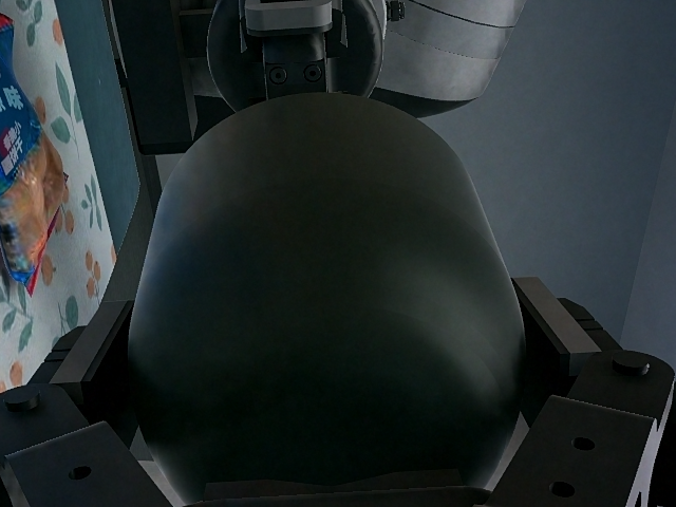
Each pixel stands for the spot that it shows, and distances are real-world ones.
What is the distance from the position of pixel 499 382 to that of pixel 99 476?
6.2 cm

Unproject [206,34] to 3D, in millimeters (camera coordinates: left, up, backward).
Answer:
(61, 102, -332)

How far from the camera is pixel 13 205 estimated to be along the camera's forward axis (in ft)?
1.532

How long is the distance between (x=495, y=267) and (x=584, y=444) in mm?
44

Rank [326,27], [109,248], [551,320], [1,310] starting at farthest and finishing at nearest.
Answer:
[109,248] > [1,310] > [326,27] > [551,320]

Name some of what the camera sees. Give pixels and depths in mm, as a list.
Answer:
- black round container (256, 335): 102 mm

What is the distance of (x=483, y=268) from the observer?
4.60 inches

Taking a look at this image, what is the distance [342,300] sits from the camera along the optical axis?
0.102 m

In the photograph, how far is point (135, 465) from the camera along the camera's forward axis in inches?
3.16

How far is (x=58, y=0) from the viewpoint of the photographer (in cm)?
65.8

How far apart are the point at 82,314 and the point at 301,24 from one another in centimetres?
53.9

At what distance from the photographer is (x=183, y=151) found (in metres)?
1.791

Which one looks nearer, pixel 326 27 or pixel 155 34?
pixel 326 27

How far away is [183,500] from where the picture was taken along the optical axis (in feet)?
0.388

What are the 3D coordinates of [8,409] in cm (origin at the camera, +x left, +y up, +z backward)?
(4.7, -2.2, -10.2)

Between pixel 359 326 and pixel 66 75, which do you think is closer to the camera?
pixel 359 326

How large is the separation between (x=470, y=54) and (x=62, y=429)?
359mm

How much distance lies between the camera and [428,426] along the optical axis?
0.349 ft
